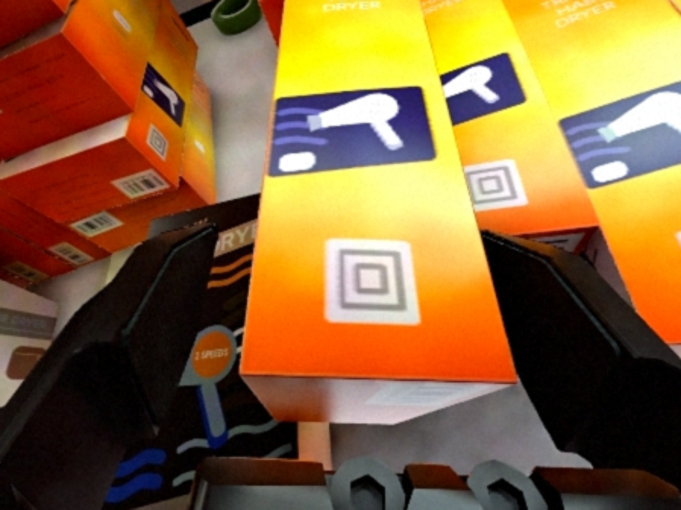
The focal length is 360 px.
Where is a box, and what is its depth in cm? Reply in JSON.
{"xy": [116, 154], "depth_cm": 23.4}
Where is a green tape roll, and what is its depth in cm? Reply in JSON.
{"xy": [231, 11], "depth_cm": 49.0}
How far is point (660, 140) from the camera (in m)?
0.117
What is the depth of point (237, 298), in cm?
20.7
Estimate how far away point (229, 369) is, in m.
0.187
